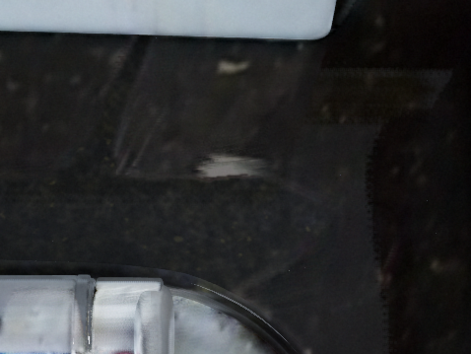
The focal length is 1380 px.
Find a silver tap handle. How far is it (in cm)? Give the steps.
Position in the image: (142, 345)
Opposite edges: (92, 351), (174, 351)
Size in pixels = 174 - 92 = 82 px
True size ≈ 3.5 cm
Depth = focal length · true size / size in pixels = 1380 · 3.5 / 82 = 58.9 cm
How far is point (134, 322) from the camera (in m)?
0.569
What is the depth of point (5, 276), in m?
0.584
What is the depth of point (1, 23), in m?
0.691
